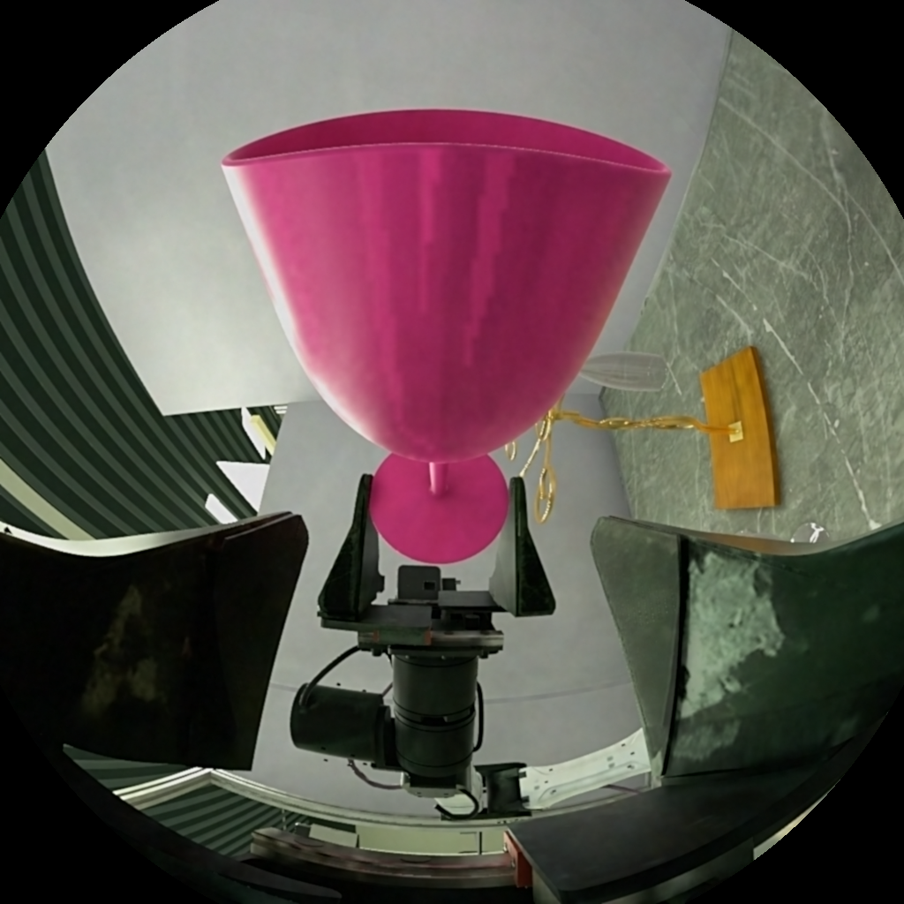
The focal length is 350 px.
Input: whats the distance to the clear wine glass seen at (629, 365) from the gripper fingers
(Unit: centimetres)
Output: About 40.7 centimetres from the clear wine glass seen at (629, 365).
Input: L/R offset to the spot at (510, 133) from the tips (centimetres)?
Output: Roughly 1.6 centimetres to the right.
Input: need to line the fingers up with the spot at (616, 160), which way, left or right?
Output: Confirmed: right.
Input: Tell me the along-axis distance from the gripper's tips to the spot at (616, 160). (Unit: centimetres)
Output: 2.1 centimetres from the fingertips.
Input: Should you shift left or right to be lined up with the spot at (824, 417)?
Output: My answer: right.
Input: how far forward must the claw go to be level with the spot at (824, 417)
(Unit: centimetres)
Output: I'd say 13.7 centimetres.
